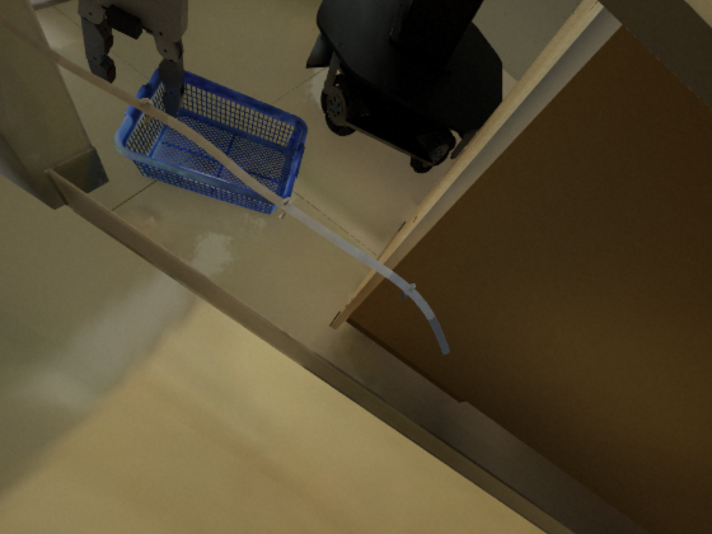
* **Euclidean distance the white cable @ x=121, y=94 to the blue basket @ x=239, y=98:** 21 inches
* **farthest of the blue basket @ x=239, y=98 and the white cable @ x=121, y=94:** the blue basket
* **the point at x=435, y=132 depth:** 38 inches
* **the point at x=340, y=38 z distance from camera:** 32 inches
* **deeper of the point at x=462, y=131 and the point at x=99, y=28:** the point at x=462, y=131
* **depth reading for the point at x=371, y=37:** 34 inches
